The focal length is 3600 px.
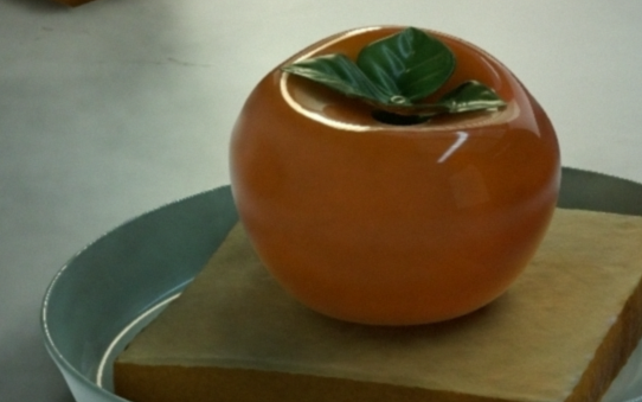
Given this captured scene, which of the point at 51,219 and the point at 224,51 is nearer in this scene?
the point at 51,219

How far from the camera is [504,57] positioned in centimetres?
113.6

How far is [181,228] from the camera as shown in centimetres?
97.0

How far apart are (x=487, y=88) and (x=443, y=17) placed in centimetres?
29.5

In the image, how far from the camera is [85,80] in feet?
3.73

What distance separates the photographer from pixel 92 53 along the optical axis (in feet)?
3.81

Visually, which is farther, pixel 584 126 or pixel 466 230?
pixel 584 126

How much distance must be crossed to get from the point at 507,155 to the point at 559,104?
23.7 cm

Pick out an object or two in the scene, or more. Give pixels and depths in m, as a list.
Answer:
- orange persimmon [422,144]: 0.849 m

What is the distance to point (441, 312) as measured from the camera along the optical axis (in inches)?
34.21

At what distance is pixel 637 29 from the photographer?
115.5 cm

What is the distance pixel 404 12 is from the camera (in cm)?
118.3

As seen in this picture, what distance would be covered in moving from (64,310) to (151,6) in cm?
29.8

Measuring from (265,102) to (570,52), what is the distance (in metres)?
0.28

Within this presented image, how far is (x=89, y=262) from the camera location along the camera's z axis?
94.2 cm

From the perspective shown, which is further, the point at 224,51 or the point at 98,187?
the point at 224,51

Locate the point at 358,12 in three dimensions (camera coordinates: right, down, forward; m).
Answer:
(0.012, -0.062, 1.186)

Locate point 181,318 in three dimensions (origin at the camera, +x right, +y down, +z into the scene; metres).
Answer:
(-0.035, 0.029, 0.896)
